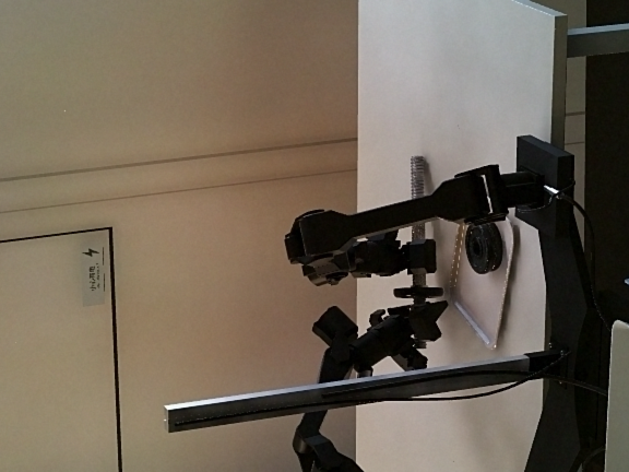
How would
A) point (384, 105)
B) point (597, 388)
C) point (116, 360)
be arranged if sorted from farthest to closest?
1. point (116, 360)
2. point (384, 105)
3. point (597, 388)

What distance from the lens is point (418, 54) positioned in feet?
14.974

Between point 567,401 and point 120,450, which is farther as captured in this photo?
point 120,450

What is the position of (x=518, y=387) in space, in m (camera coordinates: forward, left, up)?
(4.353, -0.357, -0.265)

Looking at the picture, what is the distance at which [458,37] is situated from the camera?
4.407 meters

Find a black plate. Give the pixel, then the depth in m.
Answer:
[475, 236], 4.364 m

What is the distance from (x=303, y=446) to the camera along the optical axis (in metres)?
4.316

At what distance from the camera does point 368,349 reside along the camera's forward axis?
4.478m

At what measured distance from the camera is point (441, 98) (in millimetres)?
4498

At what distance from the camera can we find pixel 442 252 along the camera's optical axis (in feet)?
14.994

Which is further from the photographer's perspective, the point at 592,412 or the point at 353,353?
the point at 353,353

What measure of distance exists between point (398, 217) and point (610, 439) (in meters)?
0.502

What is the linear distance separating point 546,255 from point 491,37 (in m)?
0.404

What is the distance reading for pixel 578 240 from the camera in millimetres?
4081

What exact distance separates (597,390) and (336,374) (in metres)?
0.550

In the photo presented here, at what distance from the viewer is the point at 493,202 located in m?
4.090

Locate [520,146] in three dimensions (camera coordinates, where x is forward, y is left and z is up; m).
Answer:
(4.144, -0.343, 0.148)

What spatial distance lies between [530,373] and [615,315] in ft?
0.603

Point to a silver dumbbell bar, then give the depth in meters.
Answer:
(418,183), 4.579 meters
